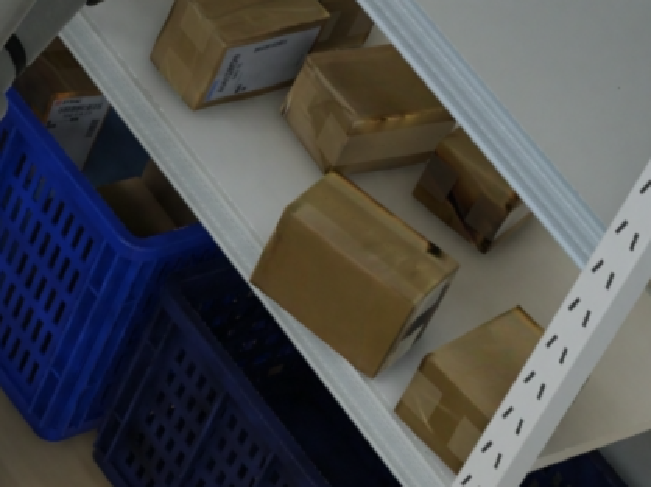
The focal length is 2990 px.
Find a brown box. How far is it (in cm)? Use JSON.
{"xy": [374, 280], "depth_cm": 284.0}
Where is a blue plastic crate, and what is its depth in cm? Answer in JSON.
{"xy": [119, 290], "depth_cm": 321.6}
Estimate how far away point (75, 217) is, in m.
3.232
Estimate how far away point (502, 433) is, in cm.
275.2
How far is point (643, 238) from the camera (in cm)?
255.3
